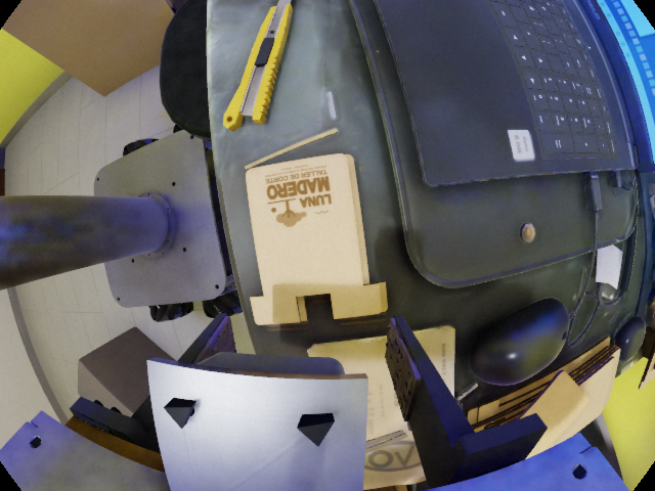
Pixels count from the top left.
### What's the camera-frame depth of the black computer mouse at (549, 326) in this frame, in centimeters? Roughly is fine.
15 centimeters.

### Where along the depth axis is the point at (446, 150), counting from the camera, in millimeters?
137 millimeters.

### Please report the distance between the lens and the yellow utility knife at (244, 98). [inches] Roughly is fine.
6 inches.

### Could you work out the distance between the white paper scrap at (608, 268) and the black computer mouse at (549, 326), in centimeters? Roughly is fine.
10 centimeters.

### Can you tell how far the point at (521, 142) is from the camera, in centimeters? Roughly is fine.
13 centimeters.

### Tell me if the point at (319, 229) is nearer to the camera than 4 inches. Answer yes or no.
No.

